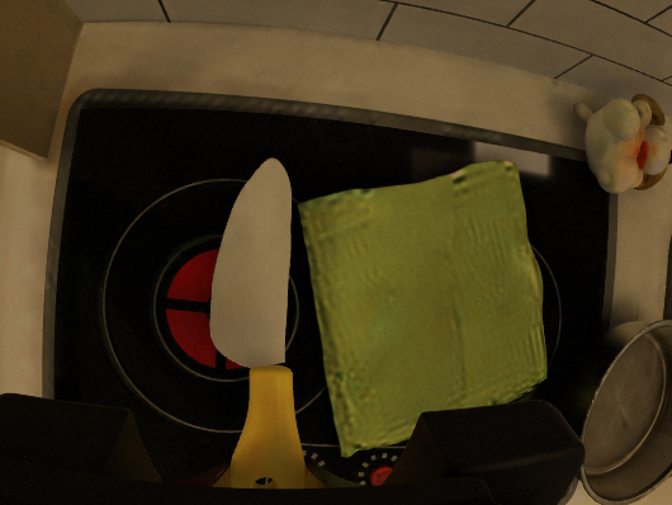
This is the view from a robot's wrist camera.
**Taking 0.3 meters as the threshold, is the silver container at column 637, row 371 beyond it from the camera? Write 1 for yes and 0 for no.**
0

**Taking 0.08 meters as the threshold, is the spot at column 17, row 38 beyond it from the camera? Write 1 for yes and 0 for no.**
1

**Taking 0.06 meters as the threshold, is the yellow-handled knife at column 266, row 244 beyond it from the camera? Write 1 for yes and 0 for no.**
1

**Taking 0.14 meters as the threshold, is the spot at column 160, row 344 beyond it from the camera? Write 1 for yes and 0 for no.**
1

